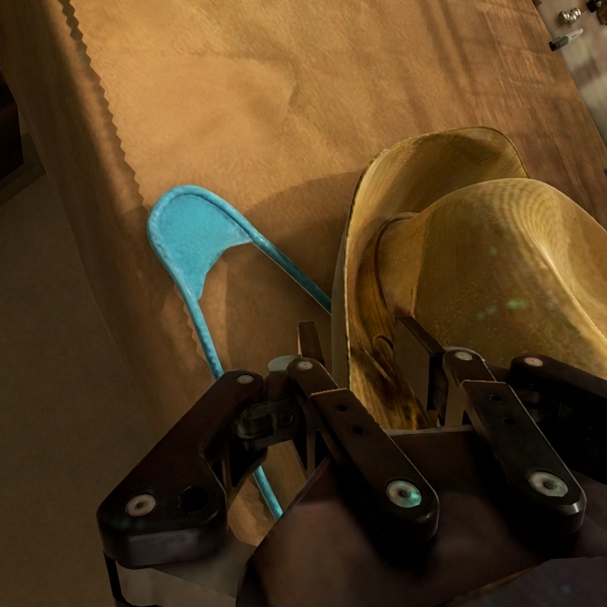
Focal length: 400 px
Estimate how far point x=130, y=118 lies from the blue hanger at x=198, y=225 in the physical scene.
Answer: roughly 8.5 centimetres
What's the distance between point x=76, y=471 and point x=31, y=53?
Answer: roughly 81.6 centimetres
how far between point x=76, y=381 and point x=47, y=5
Answer: roughly 79.2 centimetres
